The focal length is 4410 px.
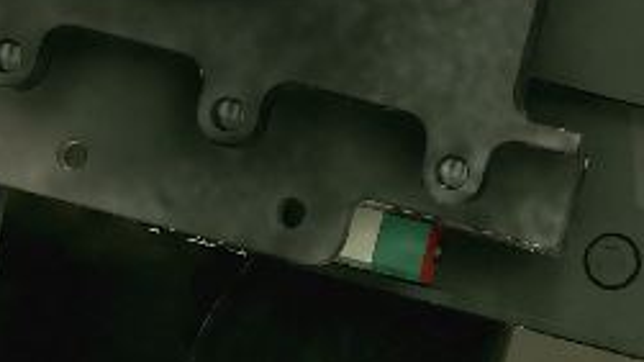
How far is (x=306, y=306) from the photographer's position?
16.05 inches

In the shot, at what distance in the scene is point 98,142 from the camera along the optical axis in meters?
0.386

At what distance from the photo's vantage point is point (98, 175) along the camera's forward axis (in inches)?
15.17

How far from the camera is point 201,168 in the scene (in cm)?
38.4

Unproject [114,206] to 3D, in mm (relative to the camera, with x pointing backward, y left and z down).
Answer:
(-385, 18, 2)

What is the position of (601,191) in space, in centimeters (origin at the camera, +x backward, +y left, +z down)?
(-39.4, -2.5, 0.1)

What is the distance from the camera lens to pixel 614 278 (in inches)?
15.48

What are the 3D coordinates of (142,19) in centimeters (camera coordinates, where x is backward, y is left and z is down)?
(-38.0, 1.5, -1.4)

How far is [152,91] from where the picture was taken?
1.263ft

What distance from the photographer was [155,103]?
0.385 m

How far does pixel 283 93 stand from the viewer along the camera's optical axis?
1.259 feet

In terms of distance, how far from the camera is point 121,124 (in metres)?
0.385
